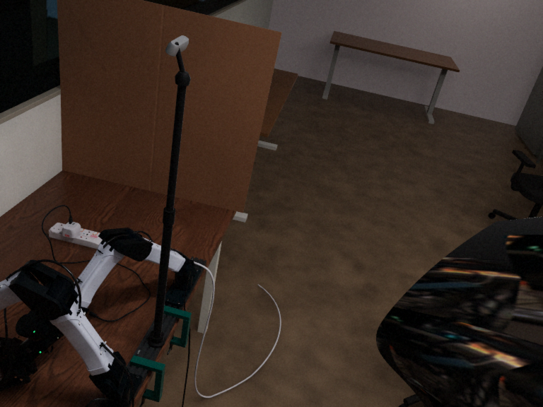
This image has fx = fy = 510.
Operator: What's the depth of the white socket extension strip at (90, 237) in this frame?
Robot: It's 6.4 ft away.
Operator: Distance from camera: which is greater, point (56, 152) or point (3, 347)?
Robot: Point (56, 152).
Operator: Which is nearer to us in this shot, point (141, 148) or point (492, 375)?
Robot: Point (492, 375) is the nearer one.
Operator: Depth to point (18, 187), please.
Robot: Maybe 6.8 ft.
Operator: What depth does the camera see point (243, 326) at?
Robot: About 9.2 ft from the camera.
